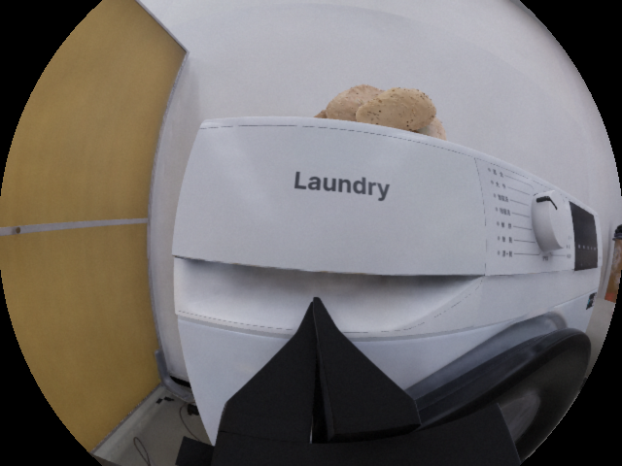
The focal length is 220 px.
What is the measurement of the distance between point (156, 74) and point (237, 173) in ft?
2.410

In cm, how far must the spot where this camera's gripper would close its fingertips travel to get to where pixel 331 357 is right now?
5.6

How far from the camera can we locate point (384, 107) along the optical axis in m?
0.166

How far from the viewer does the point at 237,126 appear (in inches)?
4.79

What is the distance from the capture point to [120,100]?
34.5cm

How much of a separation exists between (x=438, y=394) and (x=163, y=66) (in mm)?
952

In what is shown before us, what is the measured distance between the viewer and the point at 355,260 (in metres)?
0.110

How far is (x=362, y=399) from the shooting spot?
0.036 meters

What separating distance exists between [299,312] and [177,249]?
0.083 metres

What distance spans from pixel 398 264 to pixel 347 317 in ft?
0.146

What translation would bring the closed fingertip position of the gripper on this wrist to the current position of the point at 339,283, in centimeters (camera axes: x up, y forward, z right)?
(0.3, 4.3, 1.9)

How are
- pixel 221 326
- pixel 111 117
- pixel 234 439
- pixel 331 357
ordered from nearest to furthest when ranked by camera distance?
pixel 234 439 → pixel 331 357 → pixel 221 326 → pixel 111 117

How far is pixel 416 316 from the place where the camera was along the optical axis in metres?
0.112

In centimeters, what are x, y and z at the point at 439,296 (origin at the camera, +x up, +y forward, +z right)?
(-4.1, 11.6, 8.2)

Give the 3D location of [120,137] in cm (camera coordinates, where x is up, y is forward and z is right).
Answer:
(26.6, 38.9, -53.0)

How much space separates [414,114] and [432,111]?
4.0 cm

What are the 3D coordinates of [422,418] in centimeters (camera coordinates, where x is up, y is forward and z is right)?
(-11.5, 8.5, 6.9)

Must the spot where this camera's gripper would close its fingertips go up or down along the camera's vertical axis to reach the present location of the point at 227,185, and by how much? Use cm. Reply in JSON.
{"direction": "up", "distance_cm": 6.6}

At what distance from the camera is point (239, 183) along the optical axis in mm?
114

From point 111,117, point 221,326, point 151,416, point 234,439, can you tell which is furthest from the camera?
point 151,416

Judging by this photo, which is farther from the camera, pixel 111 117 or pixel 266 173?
pixel 111 117

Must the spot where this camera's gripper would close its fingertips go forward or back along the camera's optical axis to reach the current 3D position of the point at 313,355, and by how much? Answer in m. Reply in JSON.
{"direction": "back", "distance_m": 0.051}

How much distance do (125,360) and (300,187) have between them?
810mm

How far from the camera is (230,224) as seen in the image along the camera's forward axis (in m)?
0.111

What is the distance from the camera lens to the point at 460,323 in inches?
4.35

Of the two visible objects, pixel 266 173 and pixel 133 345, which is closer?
pixel 266 173
